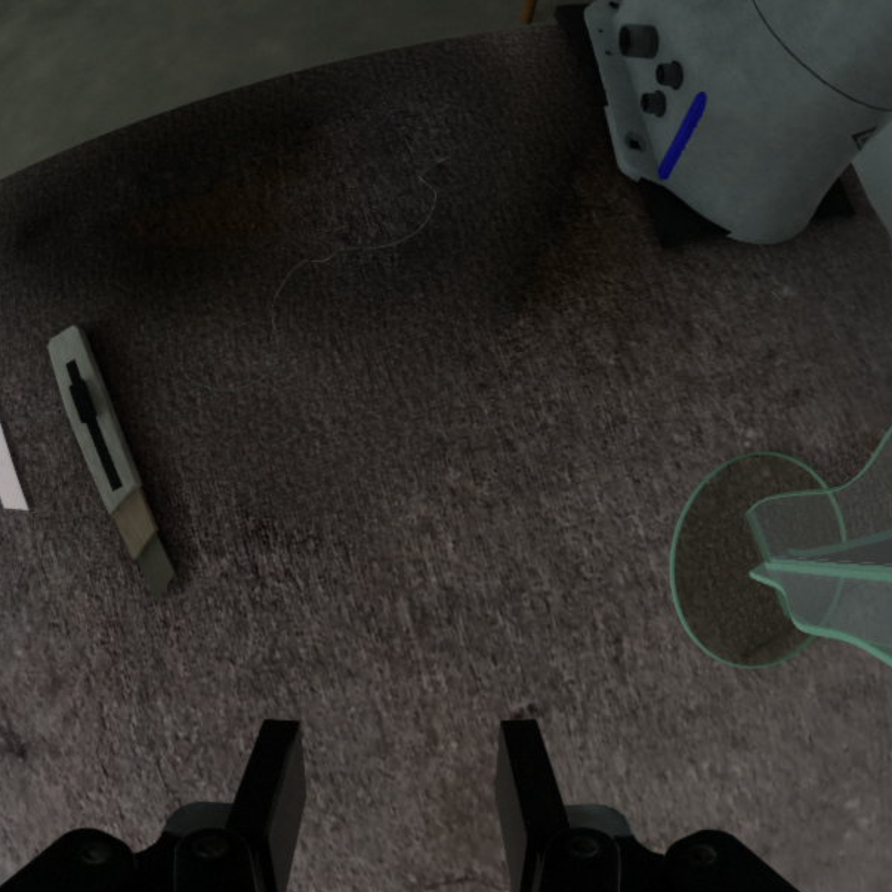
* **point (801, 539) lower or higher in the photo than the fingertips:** higher
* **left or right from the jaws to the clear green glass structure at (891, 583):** right
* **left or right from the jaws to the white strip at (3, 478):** left
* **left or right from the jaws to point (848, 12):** right
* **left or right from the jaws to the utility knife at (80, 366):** left
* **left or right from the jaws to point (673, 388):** right
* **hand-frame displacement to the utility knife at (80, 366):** 191 mm left / 80 mm up / 223 mm forward
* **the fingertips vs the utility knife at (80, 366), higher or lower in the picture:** lower
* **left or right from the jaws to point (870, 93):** right
